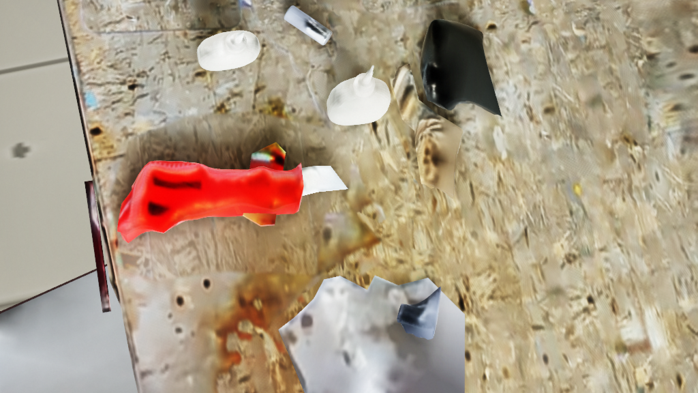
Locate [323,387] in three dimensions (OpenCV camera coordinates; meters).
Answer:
(-0.020, 0.152, 1.433)

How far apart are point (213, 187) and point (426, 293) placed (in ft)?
0.63

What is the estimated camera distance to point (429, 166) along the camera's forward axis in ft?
4.85

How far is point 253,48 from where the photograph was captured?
56.80 inches

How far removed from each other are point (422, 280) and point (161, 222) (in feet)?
0.71

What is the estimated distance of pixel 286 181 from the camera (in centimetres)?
145.3

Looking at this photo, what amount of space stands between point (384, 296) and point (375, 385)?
73 mm

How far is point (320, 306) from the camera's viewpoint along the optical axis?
144.9 cm

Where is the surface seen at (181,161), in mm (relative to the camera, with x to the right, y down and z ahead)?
(-135, -28, 1452)

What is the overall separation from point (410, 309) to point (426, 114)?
167mm

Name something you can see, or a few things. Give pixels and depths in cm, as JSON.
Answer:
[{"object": "black scrap", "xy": [457, 53], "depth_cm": 148.9}, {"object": "white blob", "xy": [352, 104], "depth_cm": 144.1}, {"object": "small angular fragment", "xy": [421, 316], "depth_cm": 144.0}]

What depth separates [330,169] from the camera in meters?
1.47

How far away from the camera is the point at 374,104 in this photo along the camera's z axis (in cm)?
144.6

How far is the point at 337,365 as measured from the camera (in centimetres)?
143.9

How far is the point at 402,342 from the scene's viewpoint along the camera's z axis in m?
1.45
